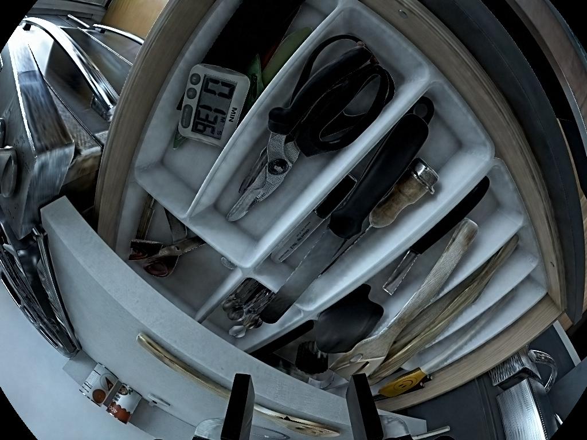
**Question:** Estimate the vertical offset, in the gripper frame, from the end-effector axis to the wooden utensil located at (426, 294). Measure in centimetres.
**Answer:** Down by 4.2 cm.

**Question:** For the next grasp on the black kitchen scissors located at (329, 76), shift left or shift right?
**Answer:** Right.

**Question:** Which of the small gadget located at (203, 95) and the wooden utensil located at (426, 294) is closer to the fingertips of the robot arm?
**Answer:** The wooden utensil.

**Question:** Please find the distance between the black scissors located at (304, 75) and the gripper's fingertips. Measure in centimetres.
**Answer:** 21.6 cm.

